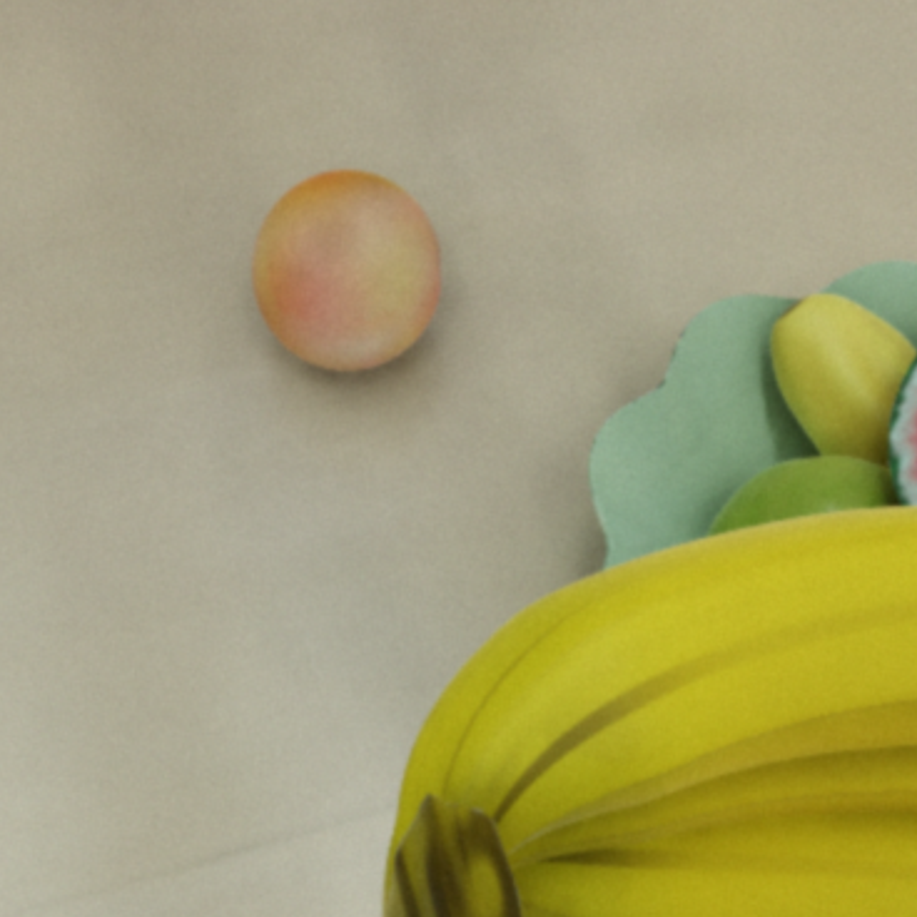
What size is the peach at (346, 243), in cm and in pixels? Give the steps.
True span: about 7.4 cm
Edge pixels: (346, 170), (346, 370)
Apparent span = 370 - 170 = 200 px
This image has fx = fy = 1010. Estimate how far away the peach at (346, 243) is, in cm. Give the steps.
Distance = focal length * true span / apparent span = 1010 * 7.4 / 200 = 37.4 cm
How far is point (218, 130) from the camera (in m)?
0.492
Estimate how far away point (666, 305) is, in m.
0.445
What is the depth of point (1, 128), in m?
0.496
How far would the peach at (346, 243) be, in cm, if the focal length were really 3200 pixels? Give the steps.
Distance = focal length * true span / apparent span = 3200 * 7.4 / 200 = 118.4 cm
